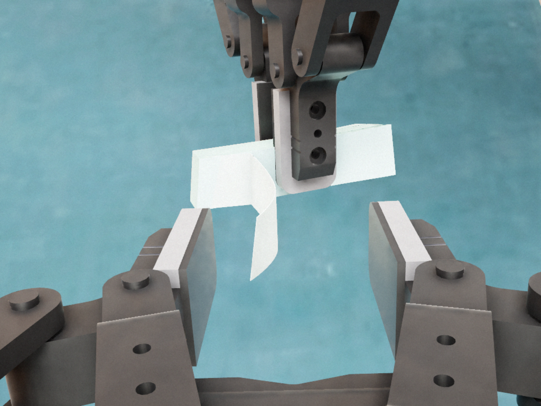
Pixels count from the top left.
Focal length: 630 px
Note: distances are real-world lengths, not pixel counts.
Euclidean distance the point at <537, 404> to the point at <180, 232>: 7.7 cm
the point at <291, 31> distance from viewpoint: 19.9 cm
estimated 3D distance, the point at <312, 15> to the point at <378, 383>: 12.0 cm
the point at <19, 313> depth (from camera): 10.6 cm
farther target (the point at <15, 393>, the point at <378, 383>): the point at <15, 393>
the point at <19, 313> → the point at <291, 31> length: 12.9 cm
the point at <312, 15> camera distance: 17.7 cm
